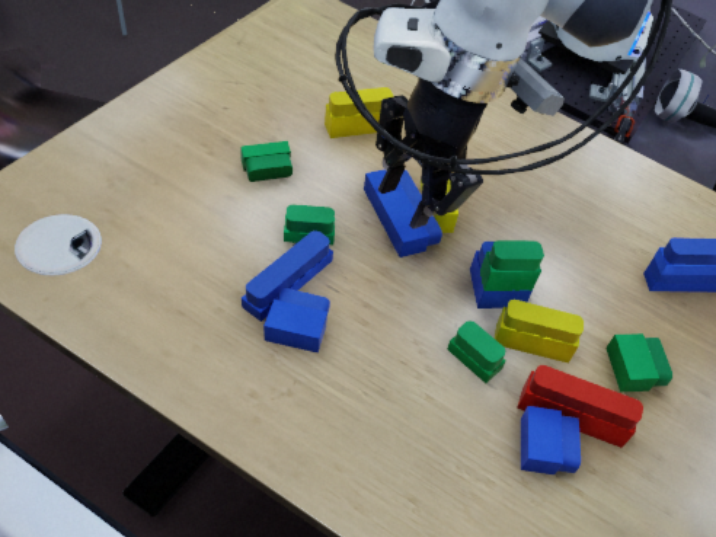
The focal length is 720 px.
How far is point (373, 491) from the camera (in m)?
0.747
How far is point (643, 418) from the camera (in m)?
0.854
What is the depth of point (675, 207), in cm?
108.5
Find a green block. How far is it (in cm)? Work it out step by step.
Pixel: (502, 271)
Opposite edges: (481, 265), (539, 265)
Size in the image = 539 - 481 = 58 px
Actual size ≈ 7.0 cm
Depth = focal length × actual size / size in the image = 720 × 7.0 / 58 = 86.9 cm
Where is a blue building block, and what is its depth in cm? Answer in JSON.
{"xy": [707, 287], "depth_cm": 98.2}
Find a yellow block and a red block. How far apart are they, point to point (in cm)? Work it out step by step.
Yellow block: pixel (561, 328), depth ≈ 83.9 cm
Red block: pixel (598, 405), depth ≈ 78.5 cm
Gap in the image plane ≈ 8.7 cm
Depth gap = 83.9 - 78.5 = 5.4 cm
Straight-line distance = √(gap in the image plane² + depth gap²) = √(8.7² + 5.4²) = 10.2 cm
